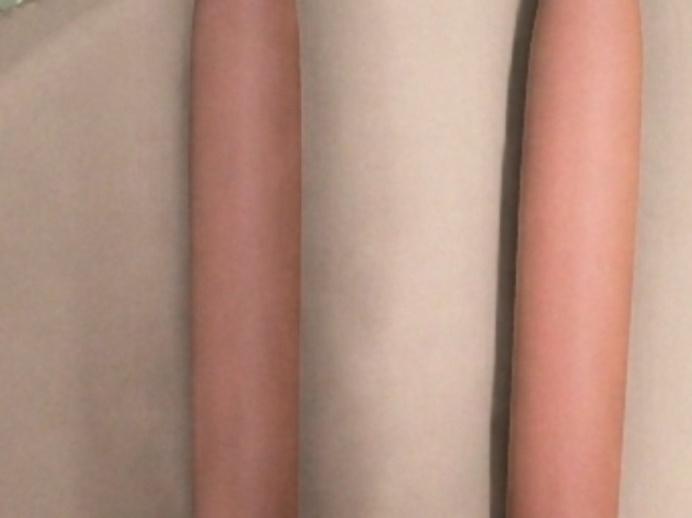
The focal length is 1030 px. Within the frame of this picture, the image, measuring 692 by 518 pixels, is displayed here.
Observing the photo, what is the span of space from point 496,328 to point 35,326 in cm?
6.7

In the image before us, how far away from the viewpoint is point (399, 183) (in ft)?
0.482

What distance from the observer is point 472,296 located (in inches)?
5.95

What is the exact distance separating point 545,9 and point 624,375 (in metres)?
0.049

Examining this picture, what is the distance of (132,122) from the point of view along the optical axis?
0.141m

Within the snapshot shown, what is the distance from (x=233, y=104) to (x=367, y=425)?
0.053 meters

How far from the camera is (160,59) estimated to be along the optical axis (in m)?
0.140

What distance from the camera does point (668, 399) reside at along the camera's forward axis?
15.7 cm

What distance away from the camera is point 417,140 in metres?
0.146

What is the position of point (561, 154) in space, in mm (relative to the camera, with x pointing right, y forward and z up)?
(27, 135, 13)

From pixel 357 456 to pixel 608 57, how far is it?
6.6 cm

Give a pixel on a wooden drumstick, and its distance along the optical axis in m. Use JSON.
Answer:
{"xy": [233, 468], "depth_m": 0.136}

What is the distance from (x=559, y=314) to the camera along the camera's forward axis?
13.8 cm

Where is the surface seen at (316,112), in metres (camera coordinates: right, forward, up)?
(-0.004, 0.144, 0.020)

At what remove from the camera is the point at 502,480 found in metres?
0.157
